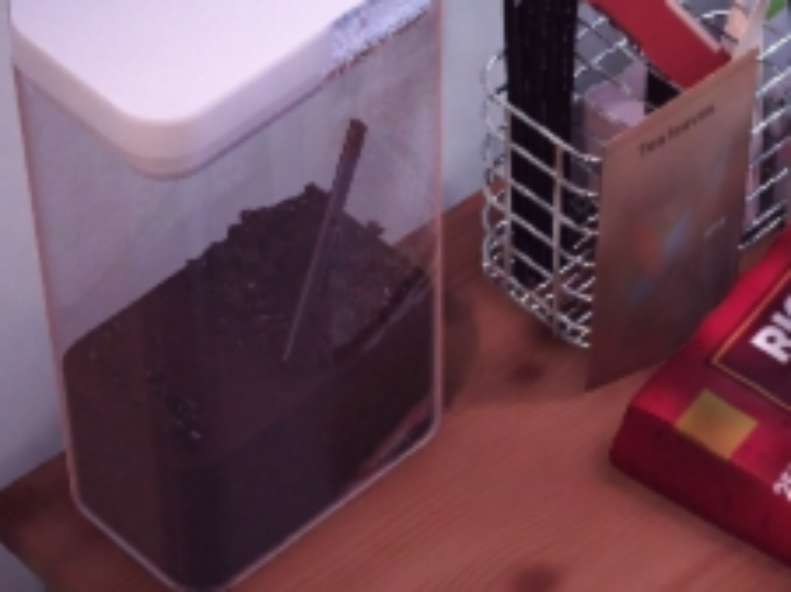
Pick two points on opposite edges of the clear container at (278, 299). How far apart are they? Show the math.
Physical size ≈ 16.6 cm
Edges: (49, 328), (440, 273)
Size in pixels = sqrt((440 - 49)^2 + (328 - 273)^2) = 395 px
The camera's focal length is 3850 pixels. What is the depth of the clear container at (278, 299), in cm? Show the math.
Depth = focal length * physical size / size in pixels = 3850 * 16.6 / 395 = 161.8 cm
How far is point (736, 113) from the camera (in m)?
1.68
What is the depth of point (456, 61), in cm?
177.4
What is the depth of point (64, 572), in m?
1.65
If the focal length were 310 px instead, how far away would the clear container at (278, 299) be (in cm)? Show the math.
Depth = focal length * physical size / size in pixels = 310 * 16.6 / 395 = 13.0 cm
